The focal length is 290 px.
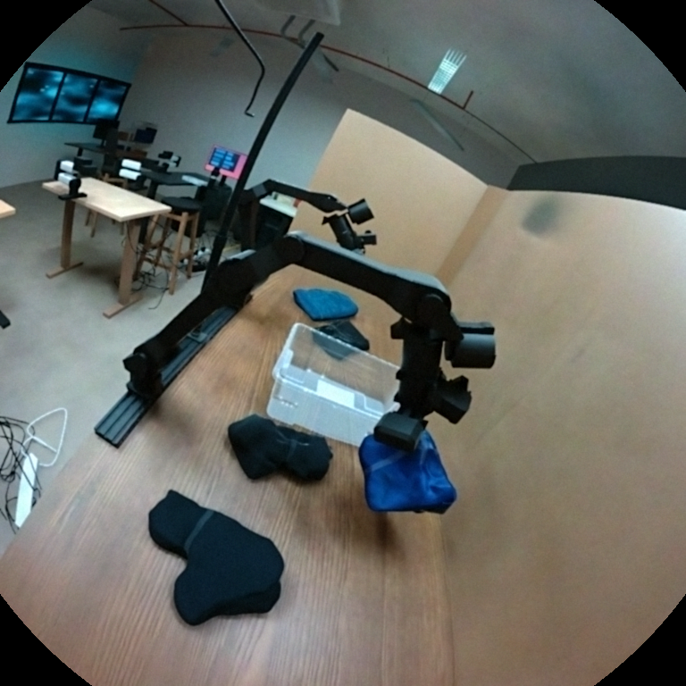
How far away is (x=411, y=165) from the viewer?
1172 millimetres

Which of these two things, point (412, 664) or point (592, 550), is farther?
point (412, 664)

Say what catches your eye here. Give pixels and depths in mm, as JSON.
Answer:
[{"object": "blue folded jeans", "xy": [341, 307], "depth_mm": 1302}]

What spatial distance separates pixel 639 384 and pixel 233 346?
0.967 metres

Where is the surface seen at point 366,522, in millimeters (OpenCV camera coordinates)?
(51, 384, 546)

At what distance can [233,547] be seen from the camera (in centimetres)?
35.1

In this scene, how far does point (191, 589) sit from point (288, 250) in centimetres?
48.5

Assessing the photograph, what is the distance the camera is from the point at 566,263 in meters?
0.574

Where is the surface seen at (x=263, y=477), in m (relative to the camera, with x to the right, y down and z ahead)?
(-0.161, 0.271, 0.533)

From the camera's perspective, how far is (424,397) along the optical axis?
15.98 inches

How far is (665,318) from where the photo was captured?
0.904ft

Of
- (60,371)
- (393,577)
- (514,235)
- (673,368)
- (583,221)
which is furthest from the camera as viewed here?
(60,371)

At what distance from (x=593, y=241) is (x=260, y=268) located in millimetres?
736

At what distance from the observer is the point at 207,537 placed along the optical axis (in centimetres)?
34.9

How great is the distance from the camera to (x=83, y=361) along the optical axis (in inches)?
47.59

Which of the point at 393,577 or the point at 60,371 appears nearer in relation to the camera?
the point at 393,577

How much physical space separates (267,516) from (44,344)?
1778mm

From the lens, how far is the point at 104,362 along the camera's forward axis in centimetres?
129.7
